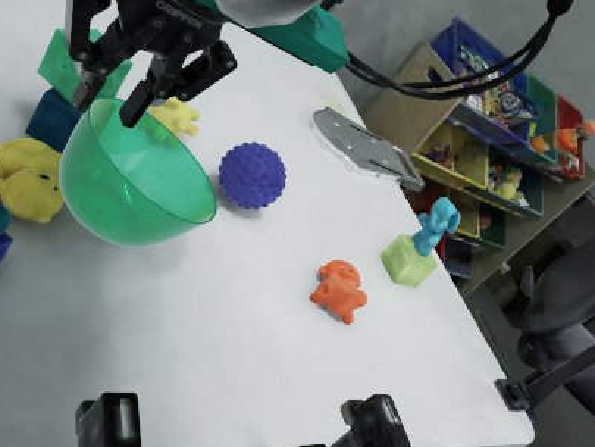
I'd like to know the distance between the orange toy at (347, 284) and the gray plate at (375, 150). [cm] 50.2
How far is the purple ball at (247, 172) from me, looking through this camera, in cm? 66.6
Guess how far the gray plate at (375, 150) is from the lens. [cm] 110.0
